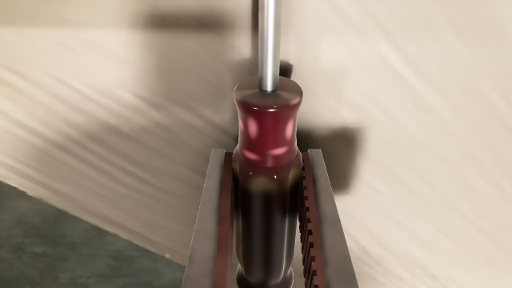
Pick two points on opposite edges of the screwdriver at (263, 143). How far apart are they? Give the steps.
True size ≈ 1.8 cm
Edges: (238, 143), (296, 144)
Size in the image = √((296 − 238)² + (144 − 143)²) = 58 px
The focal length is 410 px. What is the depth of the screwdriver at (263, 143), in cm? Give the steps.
Distance = focal length × true size / size in the image = 410 × 1.8 / 58 = 12.7 cm
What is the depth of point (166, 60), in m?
0.126
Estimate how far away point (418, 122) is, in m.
0.141
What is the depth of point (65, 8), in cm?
11.5
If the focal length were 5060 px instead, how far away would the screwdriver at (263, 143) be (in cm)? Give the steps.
Distance = focal length × true size / size in the image = 5060 × 1.8 / 58 = 157.0 cm
